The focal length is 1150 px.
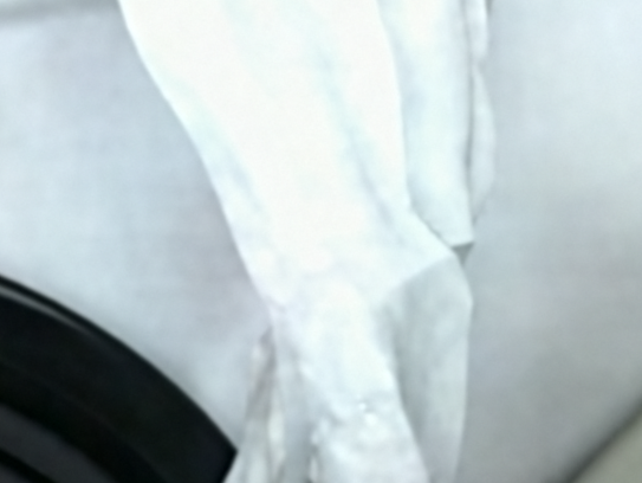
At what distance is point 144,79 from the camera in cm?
22.2

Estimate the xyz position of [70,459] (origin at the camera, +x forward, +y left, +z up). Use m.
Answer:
(0.238, 0.053, -0.046)

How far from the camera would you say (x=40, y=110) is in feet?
0.725

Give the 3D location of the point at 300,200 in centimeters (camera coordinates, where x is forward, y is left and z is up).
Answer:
(8.9, 0.2, 0.3)

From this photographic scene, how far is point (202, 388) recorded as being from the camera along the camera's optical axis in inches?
9.64

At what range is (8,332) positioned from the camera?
0.230 meters

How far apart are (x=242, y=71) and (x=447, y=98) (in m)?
0.036

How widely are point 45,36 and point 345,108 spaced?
130 millimetres

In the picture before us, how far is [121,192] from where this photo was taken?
228 mm

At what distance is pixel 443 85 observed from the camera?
0.119 meters

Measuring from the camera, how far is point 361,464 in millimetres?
80

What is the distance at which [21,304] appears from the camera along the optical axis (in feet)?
0.754

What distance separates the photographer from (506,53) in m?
0.229

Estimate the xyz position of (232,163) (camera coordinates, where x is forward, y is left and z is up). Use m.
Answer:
(0.084, 0.006, 0.006)
